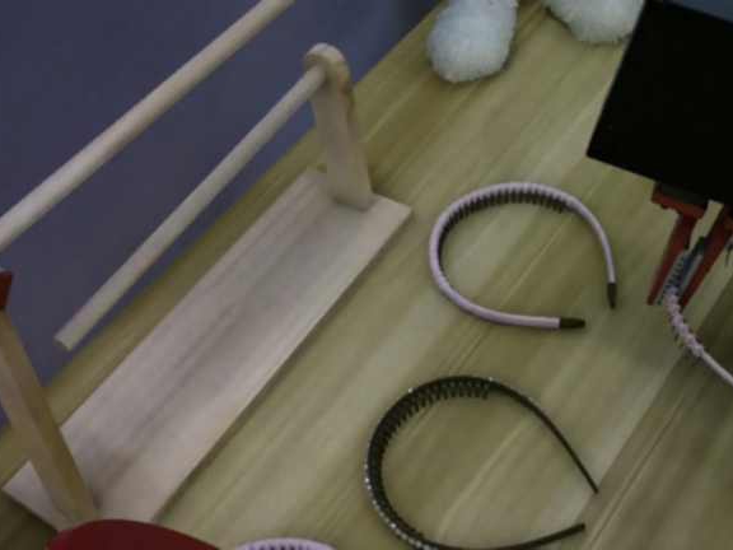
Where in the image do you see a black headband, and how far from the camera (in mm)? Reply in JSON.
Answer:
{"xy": [472, 381], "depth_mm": 683}

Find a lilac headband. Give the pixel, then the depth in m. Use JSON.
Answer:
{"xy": [508, 187], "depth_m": 0.788}

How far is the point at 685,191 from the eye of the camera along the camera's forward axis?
19.87 inches

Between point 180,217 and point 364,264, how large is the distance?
0.176 meters

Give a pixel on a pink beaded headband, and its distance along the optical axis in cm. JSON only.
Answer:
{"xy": [696, 349], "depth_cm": 52.3}

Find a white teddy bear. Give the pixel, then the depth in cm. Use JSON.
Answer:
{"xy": [482, 43], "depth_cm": 87.0}

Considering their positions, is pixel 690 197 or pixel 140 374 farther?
pixel 140 374

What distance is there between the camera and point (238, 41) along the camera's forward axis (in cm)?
58.1

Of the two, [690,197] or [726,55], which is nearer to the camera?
[726,55]

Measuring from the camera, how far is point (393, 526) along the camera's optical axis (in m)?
0.620

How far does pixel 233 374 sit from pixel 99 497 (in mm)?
119

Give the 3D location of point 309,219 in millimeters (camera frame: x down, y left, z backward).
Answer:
(-43, 44, -801)

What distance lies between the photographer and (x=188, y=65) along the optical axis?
56.2 cm

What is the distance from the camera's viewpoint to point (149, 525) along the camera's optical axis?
0.621 feet

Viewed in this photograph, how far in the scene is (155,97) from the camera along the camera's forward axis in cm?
54.6

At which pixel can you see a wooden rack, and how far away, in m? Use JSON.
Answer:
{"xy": [99, 462], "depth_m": 0.680}

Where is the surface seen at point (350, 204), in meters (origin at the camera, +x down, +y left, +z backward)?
(-0.054, 0.012, -0.801)

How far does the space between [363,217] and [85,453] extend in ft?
0.879

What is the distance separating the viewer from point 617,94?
0.482 m

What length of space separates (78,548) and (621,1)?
0.815 meters

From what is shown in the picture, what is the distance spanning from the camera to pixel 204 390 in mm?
708

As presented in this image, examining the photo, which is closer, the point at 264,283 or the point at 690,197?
the point at 690,197
